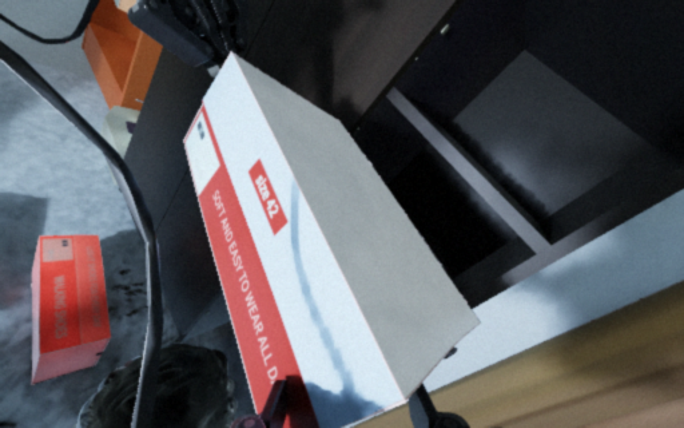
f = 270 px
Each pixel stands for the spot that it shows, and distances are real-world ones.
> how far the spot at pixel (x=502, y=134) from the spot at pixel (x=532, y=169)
9.9 cm
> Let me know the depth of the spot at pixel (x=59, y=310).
58.8 cm
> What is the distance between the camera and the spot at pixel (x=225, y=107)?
24.5 cm
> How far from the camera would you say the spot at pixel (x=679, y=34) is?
27.5 cm
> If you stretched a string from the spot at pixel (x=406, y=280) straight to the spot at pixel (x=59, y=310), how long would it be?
78.1 cm
